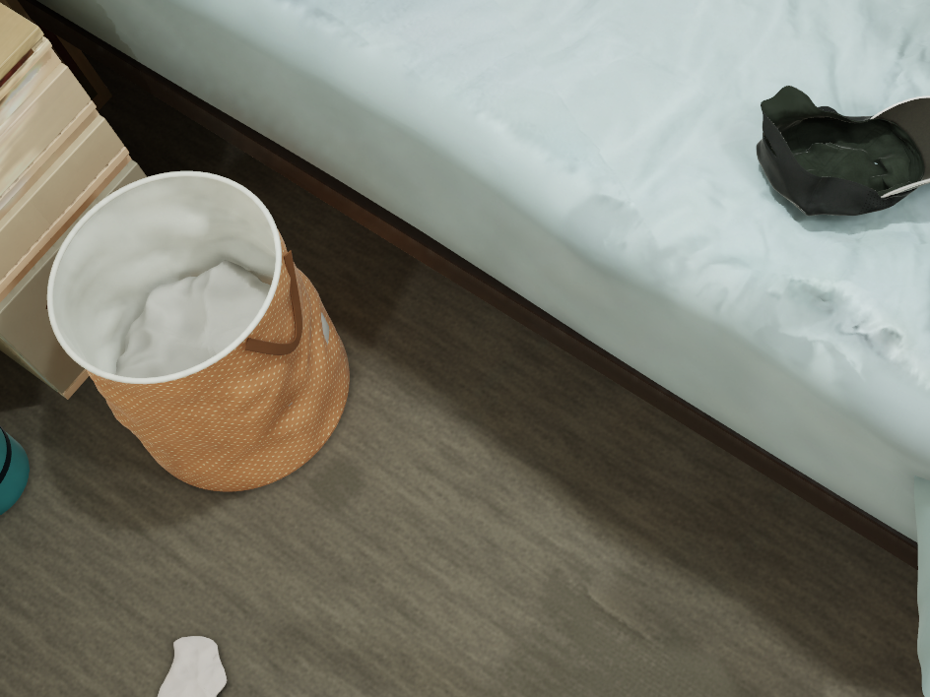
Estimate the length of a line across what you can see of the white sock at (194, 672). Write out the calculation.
Physical span ≈ 9.7 cm
Edge pixels: (168, 672), (224, 672)
Apparent span = 224 − 168 = 56 px
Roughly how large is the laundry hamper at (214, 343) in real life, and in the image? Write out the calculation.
Physical span ≈ 57.0 cm
Edge pixels: (104, 198), (305, 463)
Apparent span = √((305 − 104)² + (463 − 198)²) = 333 px
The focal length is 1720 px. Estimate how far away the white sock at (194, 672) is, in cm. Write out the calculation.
Depth = focal length × physical span / apparent span = 1720 × 9.7 / 56 = 297.9 cm
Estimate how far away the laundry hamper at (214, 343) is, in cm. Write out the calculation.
Depth = focal length × physical span / apparent span = 1720 × 57.0 / 333 = 294.4 cm
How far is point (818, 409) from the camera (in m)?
2.21
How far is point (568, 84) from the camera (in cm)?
233.5
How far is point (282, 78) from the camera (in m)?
2.56
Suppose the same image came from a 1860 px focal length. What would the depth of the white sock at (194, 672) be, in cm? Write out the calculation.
Depth = focal length × physical span / apparent span = 1860 × 9.7 / 56 = 322.2 cm
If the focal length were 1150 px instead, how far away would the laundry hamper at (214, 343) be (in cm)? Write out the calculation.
Depth = focal length × physical span / apparent span = 1150 × 57.0 / 333 = 196.8 cm
